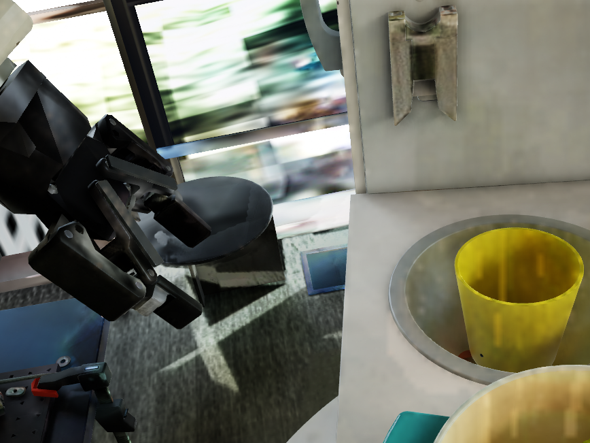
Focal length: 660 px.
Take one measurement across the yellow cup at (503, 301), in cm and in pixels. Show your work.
Real size ≈ 7.1 cm
Endpoints: (462, 309), (579, 287)
Size in the image = √((579 - 462)² + (309 - 287)²) = 119 px
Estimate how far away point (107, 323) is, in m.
0.98
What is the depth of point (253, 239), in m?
1.91
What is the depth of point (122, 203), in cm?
38.7
